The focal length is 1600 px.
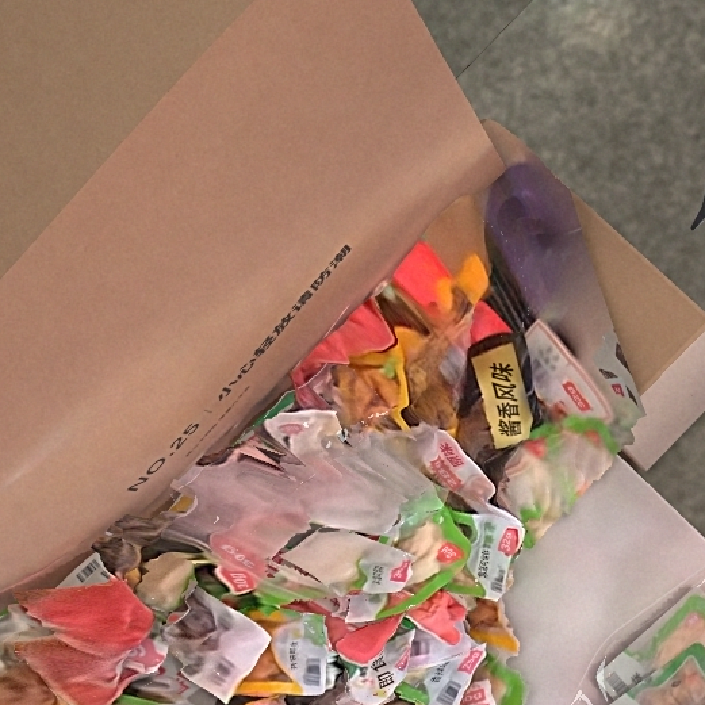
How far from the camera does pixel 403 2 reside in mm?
1174

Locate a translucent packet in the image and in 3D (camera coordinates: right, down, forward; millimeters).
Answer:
[223, 631], at (-123, 266, 1561)

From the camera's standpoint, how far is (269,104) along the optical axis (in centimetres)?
114.6

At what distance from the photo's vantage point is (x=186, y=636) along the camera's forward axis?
155.3 cm

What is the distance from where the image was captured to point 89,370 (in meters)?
1.244

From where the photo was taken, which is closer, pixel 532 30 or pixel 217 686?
pixel 217 686

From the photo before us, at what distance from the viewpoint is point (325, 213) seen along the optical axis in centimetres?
139.4

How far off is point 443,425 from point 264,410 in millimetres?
187

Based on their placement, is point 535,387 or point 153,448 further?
point 535,387

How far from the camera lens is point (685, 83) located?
2.423 m

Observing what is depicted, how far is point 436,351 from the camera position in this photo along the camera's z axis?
5.391ft

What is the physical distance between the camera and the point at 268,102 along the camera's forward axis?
3.743 feet

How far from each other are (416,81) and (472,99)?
1.201m

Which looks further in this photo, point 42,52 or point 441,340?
point 441,340

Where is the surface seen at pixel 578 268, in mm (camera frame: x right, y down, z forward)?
(236, -87, 1666)

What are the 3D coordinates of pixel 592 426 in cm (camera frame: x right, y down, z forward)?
(24.4, 7.5, 163.6)

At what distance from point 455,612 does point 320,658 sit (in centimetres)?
13.8

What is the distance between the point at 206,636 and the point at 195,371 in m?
0.282
